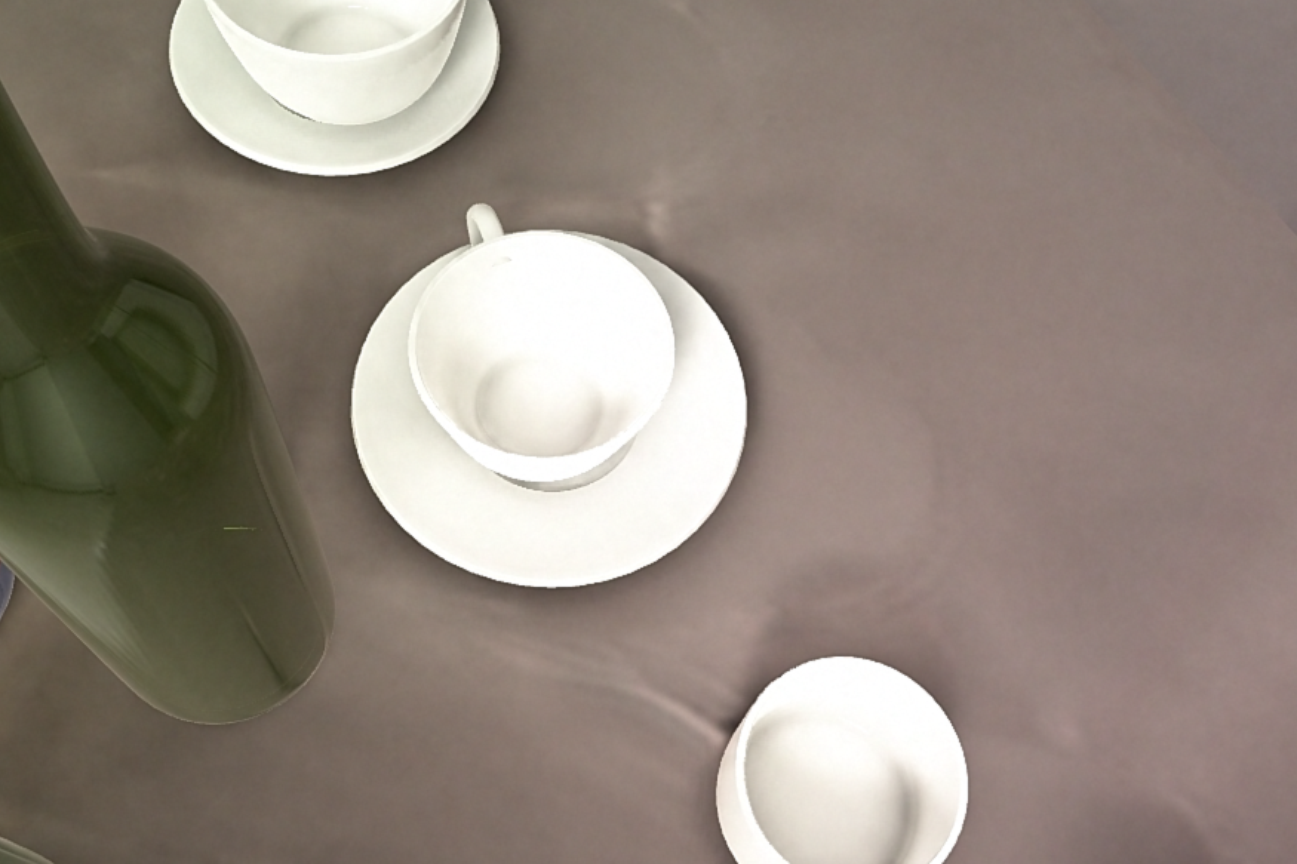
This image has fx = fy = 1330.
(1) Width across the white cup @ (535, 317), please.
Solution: I'd say 90mm.
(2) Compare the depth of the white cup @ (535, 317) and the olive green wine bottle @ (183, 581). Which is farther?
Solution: The white cup, by depth.
